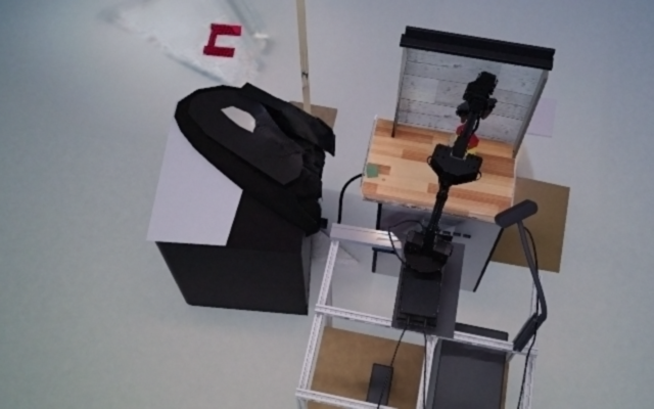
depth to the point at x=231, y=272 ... 212 cm
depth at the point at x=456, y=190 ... 198 cm
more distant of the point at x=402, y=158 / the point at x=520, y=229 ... The point at x=402, y=158
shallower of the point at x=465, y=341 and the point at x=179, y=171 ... The point at x=465, y=341
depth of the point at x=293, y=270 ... 207 cm
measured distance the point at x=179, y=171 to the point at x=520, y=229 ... 98 cm
